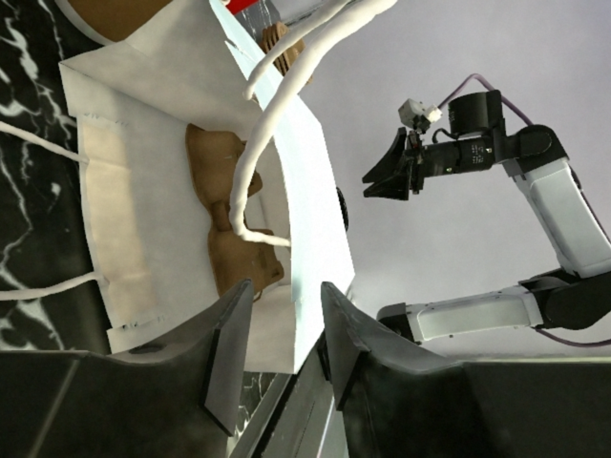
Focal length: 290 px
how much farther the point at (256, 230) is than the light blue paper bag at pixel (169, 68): 15.0 cm
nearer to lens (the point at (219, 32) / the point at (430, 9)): The point at (219, 32)
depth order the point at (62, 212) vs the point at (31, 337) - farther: The point at (62, 212)
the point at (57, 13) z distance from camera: 19.2 cm
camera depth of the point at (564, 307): 46.9 cm
